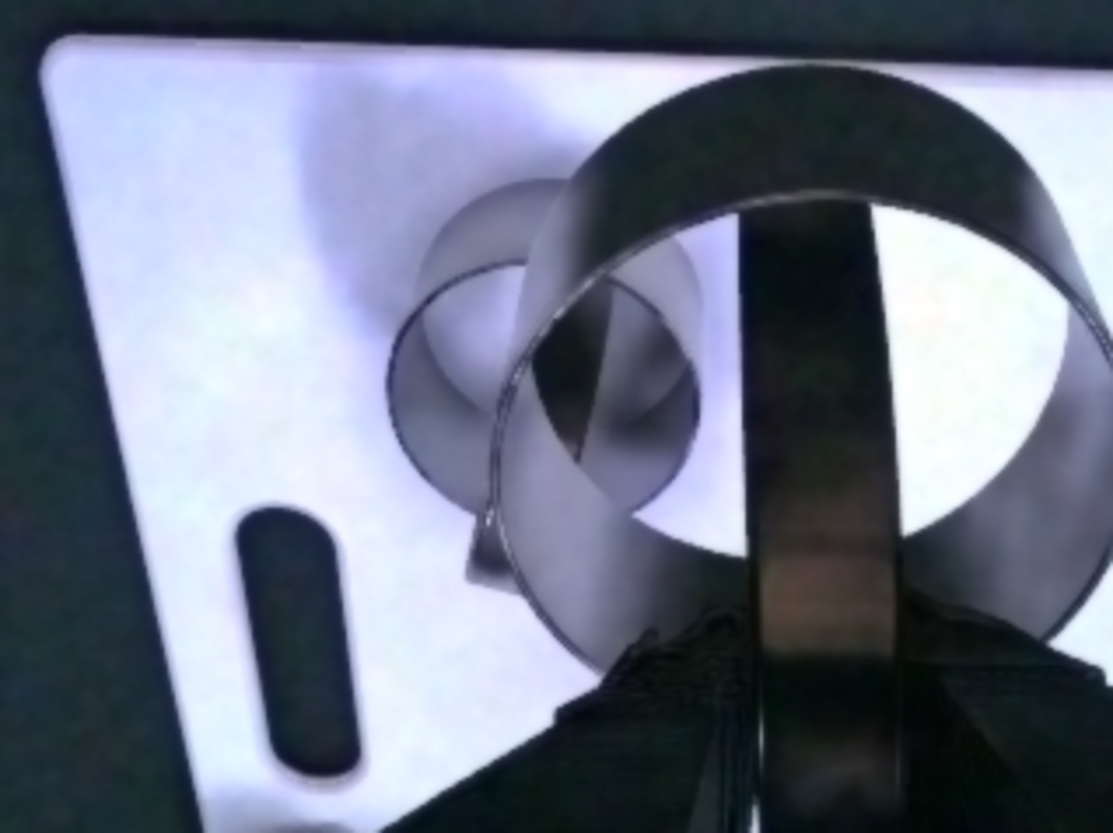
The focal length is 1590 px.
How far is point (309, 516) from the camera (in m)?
0.336
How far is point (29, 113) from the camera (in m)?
0.290
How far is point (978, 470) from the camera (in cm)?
32.0
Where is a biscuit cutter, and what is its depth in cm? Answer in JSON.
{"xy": [810, 218], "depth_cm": 13.9}
